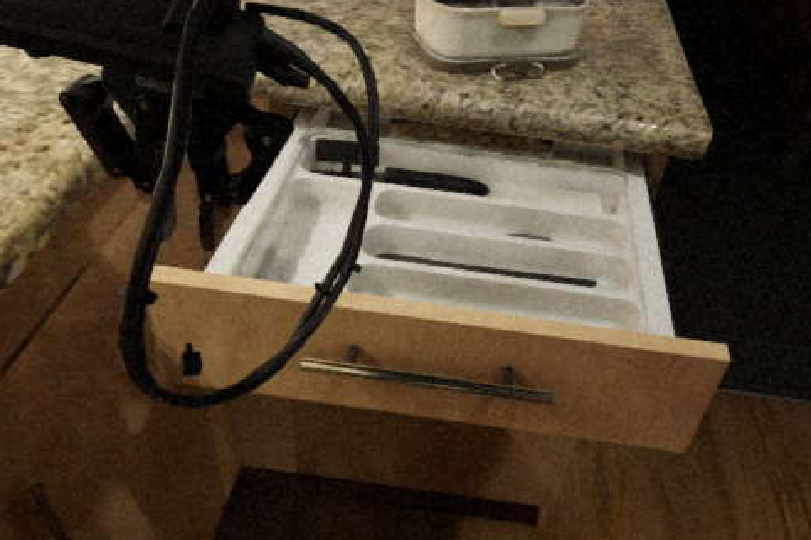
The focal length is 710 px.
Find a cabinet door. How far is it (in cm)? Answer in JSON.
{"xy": [54, 483], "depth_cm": 66.7}
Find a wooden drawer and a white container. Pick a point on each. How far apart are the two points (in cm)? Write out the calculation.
Wooden drawer: pixel (409, 364), depth ≈ 59.2 cm
White container: pixel (453, 14), depth ≈ 75.3 cm
Offset in the image plane ≈ 36.6 cm
Depth offset = 75.3 − 59.2 = 16.1 cm
Straight-line distance = √(offset in the image plane² + depth offset²) = √(36.6² + 16.1²) = 40.0 cm
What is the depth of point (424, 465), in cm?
124.1
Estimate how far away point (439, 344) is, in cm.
57.3
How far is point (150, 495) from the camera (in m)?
0.897
